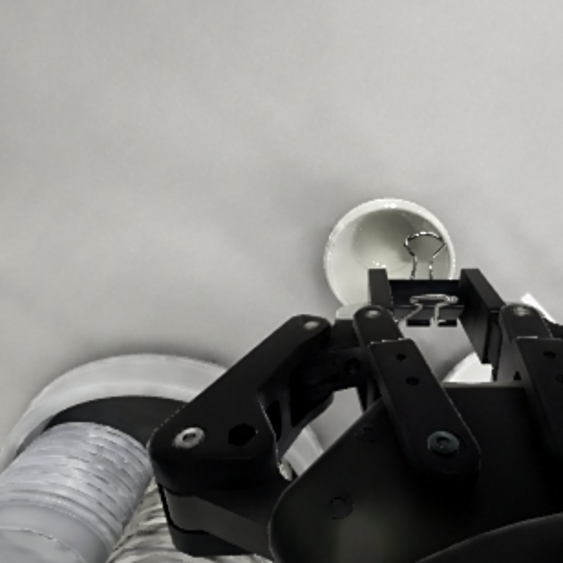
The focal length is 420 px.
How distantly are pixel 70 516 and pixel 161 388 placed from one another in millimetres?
82

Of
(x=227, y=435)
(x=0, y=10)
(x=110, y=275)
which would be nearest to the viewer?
(x=227, y=435)

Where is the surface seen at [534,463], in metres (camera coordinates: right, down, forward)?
(0.046, 0.033, 0.069)

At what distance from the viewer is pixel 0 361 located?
322 millimetres

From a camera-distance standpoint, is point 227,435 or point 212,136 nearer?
point 227,435

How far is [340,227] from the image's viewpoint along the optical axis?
19.3cm

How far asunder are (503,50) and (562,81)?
1.39 inches

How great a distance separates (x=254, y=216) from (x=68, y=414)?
7.31 inches

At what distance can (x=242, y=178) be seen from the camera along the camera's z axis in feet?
0.801

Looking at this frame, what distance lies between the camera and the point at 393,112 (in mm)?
216

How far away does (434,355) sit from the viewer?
267 millimetres

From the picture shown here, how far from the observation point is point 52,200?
0.269 meters

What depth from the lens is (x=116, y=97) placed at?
0.786 feet

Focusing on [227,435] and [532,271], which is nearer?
[227,435]

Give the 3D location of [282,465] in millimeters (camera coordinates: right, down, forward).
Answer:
(4, 125, 289)

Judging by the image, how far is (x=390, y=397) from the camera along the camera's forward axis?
8.2 cm

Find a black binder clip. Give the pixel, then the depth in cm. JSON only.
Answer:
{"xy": [434, 302], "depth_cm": 15.4}

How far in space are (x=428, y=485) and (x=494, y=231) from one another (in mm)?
203
